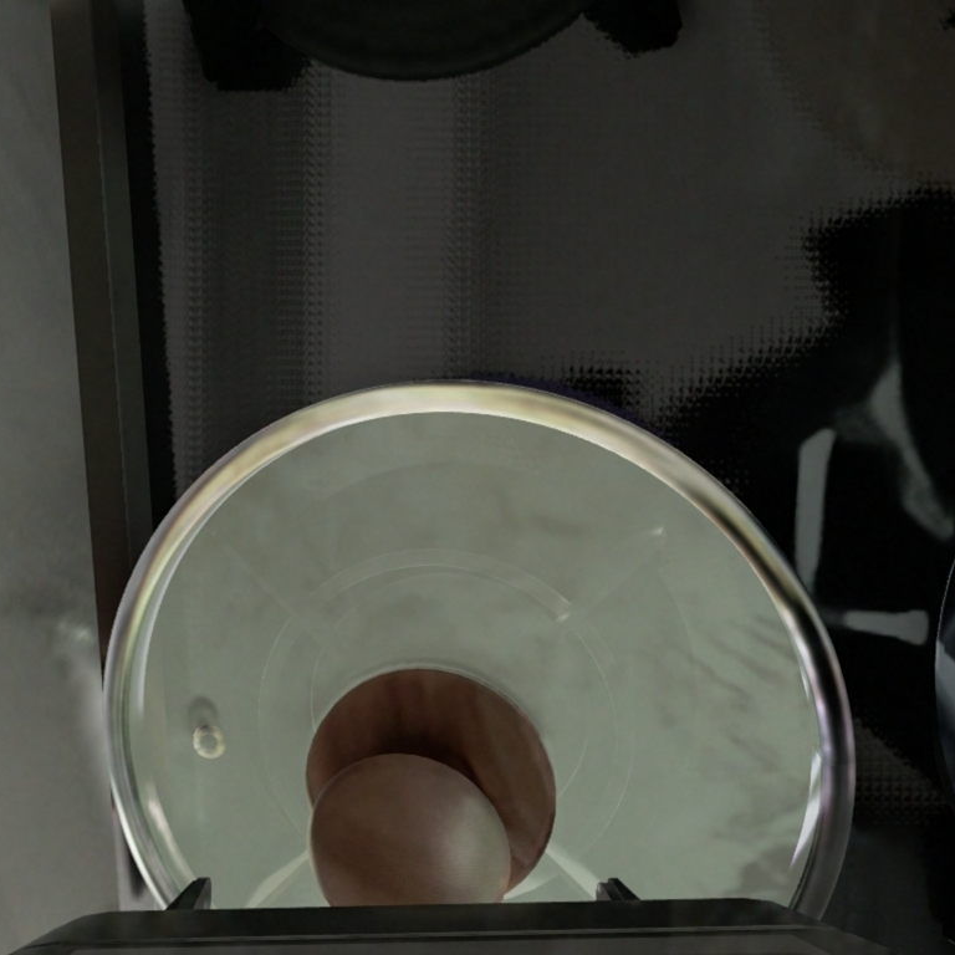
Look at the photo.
Q: Along the tool's pointing axis, how far past the tip is the surface at (729, 11) (cm)? Roughly is fine. Format: JSON
A: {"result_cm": 12}
Q: Advance the TCP 18 cm along its approach direction: would it remain short of the surface at (935, 780)? Format: JSON
A: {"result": false}
Q: vertical offset of the surface at (121, 505) from the tool axis in the gripper's frame (cm)? Roughly is fine. Format: JSON Positive means down.
A: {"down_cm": -4}
Q: Which way to the surface at (729, 11) from the tool tip, left or right? Format: JSON
A: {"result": "right"}
Q: What is the projected distance from the fingertips to the surface at (121, 505) along the approach direction (cm)? Roughly is fine. Format: JSON
A: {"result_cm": 13}
Q: How far apart sideways are the gripper tips and the surface at (935, 780), and in what direction (cm)? Roughly is fine. Format: JSON Count left as positive.
A: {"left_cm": -16}
Q: For pointing straight at the surface at (729, 11), is the needed shift up or down in the camera frame? Format: JSON
A: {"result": "up"}
Q: How much left-right adjustment before the fingers are lined up with the surface at (121, 505) (cm)? Roughly is fine. Format: JSON Use signs: + is left.
A: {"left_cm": 9}
